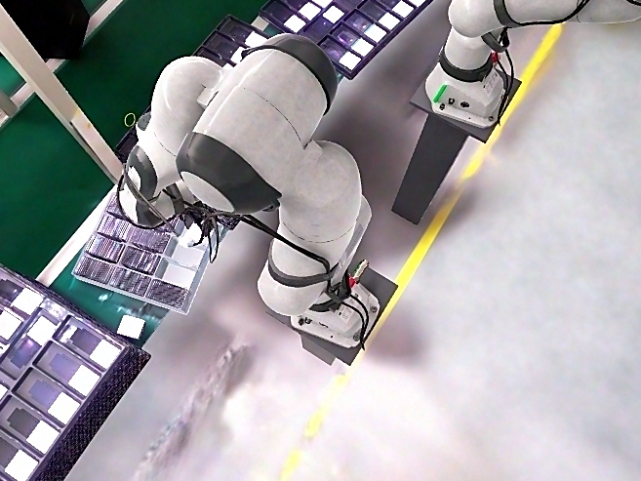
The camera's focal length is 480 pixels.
Q1. Need the closer of the surface at (x=127, y=84) and the surface at (x=64, y=276) to the camera. Reply in plain English.
A1. That's the surface at (x=64, y=276).

Q2. Need the closer of the translucent compartment tray seen at (x=179, y=260) and the surface at (x=64, y=91) to the camera. Reply in plain English.
A2. That's the surface at (x=64, y=91).

Q3. Need the closer of the surface at (x=117, y=192) and the surface at (x=132, y=305) to the camera. Reply in plain English.
A3. That's the surface at (x=117, y=192).

